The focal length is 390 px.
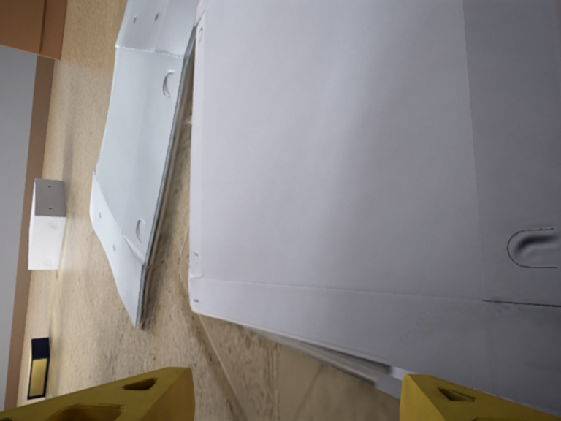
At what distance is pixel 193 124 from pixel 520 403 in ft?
0.90

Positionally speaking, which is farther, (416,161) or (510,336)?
(416,161)

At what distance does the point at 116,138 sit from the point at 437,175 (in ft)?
1.55

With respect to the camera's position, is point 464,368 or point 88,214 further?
point 88,214

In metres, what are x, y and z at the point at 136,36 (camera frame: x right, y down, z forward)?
(-0.175, -0.212, 0.479)

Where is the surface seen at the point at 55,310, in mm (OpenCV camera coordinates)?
(-685, 306, 1198)

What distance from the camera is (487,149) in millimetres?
112

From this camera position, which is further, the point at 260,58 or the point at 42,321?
the point at 42,321

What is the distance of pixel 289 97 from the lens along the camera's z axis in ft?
0.64

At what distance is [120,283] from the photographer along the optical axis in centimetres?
46.4

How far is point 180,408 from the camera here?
8.3cm

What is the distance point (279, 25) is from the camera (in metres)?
0.21

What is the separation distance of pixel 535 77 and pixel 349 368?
0.392ft

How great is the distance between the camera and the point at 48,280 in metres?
1.48

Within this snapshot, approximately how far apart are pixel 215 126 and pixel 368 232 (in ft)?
0.53

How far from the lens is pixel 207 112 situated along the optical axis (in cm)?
28.7

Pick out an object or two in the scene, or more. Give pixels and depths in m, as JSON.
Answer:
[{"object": "small box", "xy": [39, 365], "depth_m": 1.228}, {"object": "flattened white box", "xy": [137, 83], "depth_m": 0.442}, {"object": "flat grey panel", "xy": [381, 366], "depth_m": 0.143}]

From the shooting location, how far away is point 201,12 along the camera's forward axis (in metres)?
0.32
